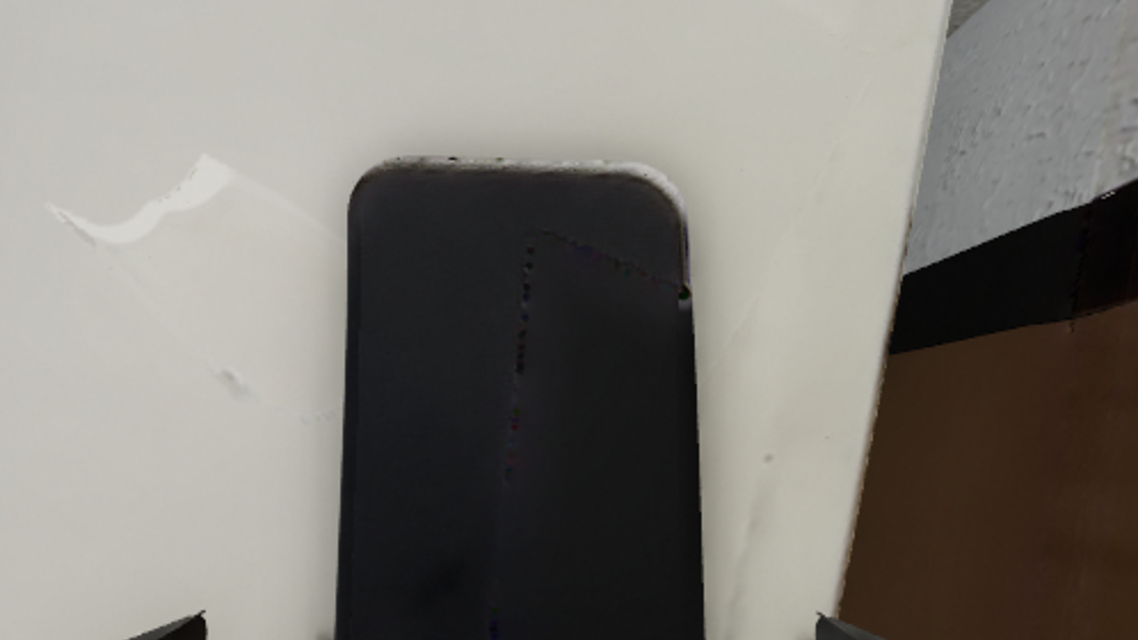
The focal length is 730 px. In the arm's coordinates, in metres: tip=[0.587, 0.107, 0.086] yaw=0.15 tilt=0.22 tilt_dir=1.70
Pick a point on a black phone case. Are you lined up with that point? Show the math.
Black phone case: pixel (474, 344)
Going straight down, the gripper lands at: (509, 579)
Error right in the picture: about -0.007 m
Error up in the picture: about 0.046 m
Picture right, in the arm's axes = (cos(yaw), sin(yaw)) = (cos(0.15), sin(0.15)) = (0.989, 0.149)
Picture up, in the arm's axes = (-sin(yaw), cos(yaw)) = (-0.149, 0.989)
Move = error right * picture right + error up * picture up = -0.007 * (0.989, 0.149) + 0.046 * (-0.149, 0.989) = (-0.014, 0.044) m
New position = tip + move = (0.587, 0.107) + (-0.014, 0.044) = (0.573, 0.151) m
Length of the move = sqrt((-0.014)^2 + 0.044^2) = 0.046 m
Lined up (within 0.02 m)? 0.046 >= 0.02, so no
